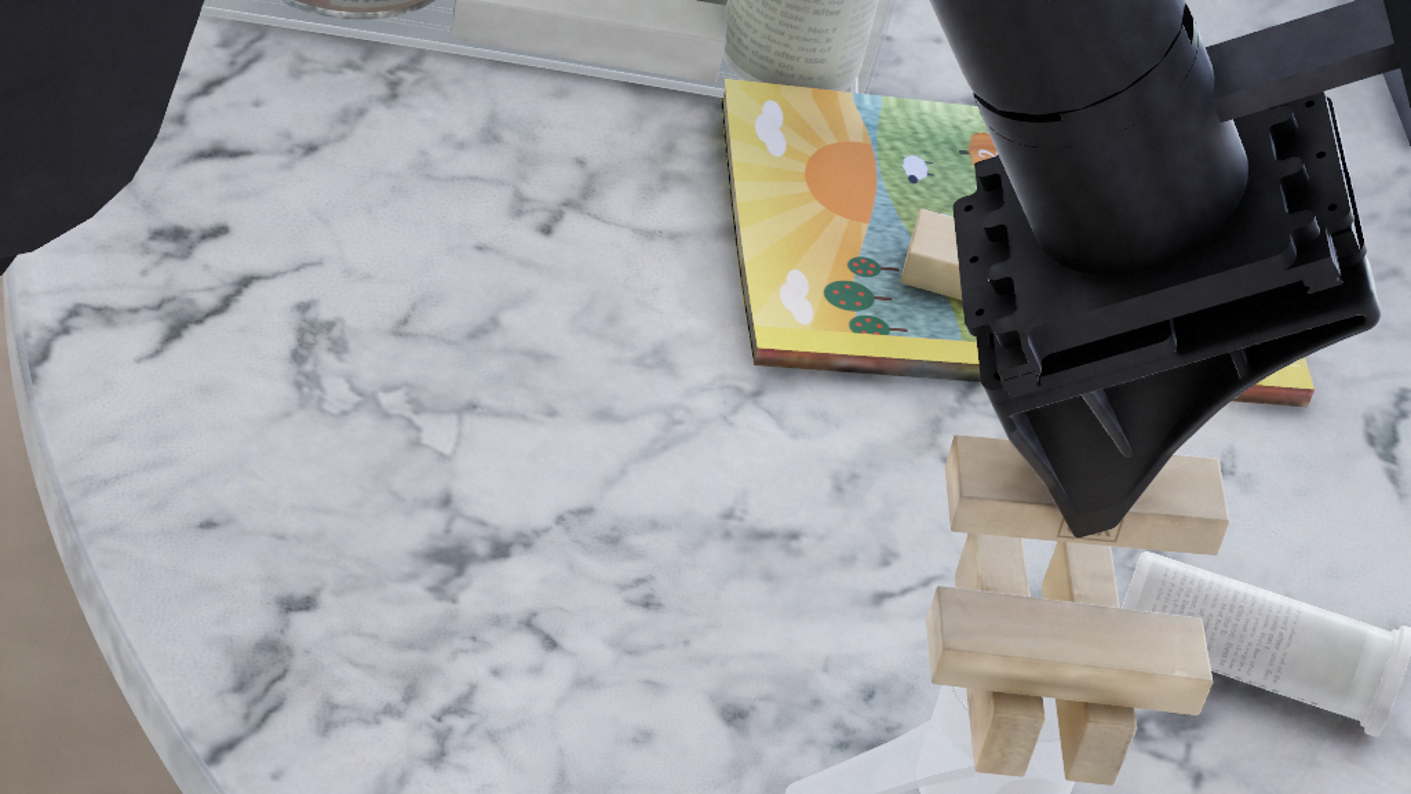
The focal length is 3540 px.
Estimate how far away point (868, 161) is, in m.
1.220
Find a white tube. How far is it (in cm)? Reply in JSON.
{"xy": [1250, 627], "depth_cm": 106.6}
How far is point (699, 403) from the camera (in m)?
1.132
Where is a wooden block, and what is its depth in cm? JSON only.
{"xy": [956, 636], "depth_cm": 95.1}
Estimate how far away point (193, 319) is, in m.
1.116
